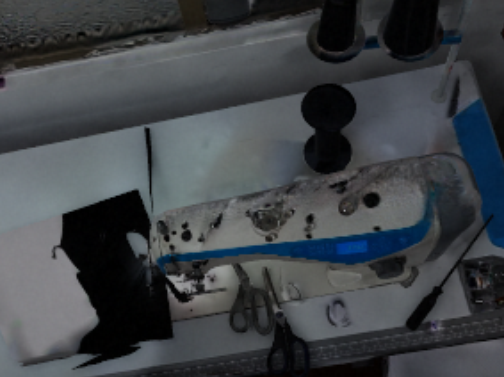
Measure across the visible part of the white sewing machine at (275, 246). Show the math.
Actual size ≈ 53.3 cm
Edges: (163, 272), (482, 201)
Size in pixels = √((482 − 163)² + (272 − 201)²) = 327 px
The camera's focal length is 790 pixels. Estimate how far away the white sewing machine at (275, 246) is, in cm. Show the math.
Distance from the camera = focal length × actual size / size in pixels = 790 × 53.3 / 327 = 128.8 cm
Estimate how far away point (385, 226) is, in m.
1.25
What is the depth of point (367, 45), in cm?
135.8
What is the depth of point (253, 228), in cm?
129.1
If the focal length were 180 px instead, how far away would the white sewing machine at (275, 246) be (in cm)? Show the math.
Distance from the camera = focal length × actual size / size in pixels = 180 × 53.3 / 327 = 29.3 cm
